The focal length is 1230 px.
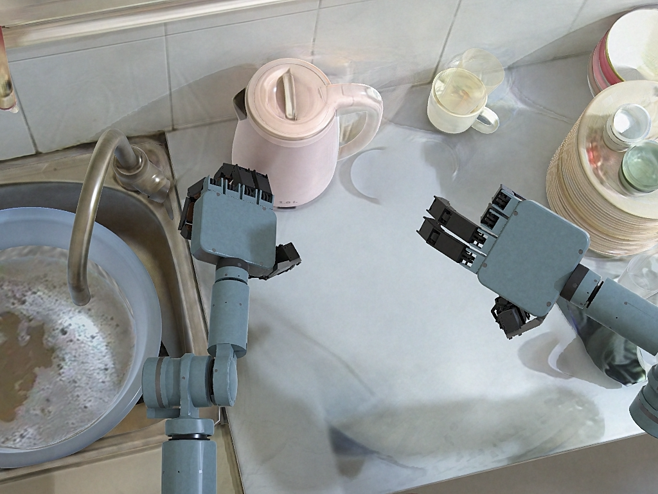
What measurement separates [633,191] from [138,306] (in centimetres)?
72.3

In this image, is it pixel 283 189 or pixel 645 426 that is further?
pixel 283 189

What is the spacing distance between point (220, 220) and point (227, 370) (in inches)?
8.19

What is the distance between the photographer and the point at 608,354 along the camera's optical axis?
1.697 m

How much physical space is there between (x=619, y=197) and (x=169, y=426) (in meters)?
0.671

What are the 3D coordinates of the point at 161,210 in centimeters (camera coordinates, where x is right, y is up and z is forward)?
(-24.4, 5.3, 179.0)

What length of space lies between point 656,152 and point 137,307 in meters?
0.769

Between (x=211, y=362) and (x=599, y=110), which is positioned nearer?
(x=211, y=362)

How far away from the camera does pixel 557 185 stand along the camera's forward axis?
69.58 inches

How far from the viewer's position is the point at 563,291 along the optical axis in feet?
4.403

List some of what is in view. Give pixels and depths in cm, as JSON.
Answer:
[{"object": "tap lever", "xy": [164, 193], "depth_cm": 174.8}, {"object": "small white cup", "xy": [628, 120], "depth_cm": 166.1}, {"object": "cream-white mug", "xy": [441, 114], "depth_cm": 179.8}, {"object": "pink electric kettle", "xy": [285, 130], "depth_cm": 159.3}, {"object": "metallic faucet spout", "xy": [112, 141], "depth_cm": 147.5}]

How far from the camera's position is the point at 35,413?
176.7 centimetres

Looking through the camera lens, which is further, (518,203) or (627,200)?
(627,200)

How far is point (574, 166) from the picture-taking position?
5.536 feet

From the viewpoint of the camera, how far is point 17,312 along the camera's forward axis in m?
1.835

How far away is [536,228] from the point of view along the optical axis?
1348mm

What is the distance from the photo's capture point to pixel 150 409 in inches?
58.59

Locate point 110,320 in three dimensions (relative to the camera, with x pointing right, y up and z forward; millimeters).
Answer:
(-327, -110, 1838)
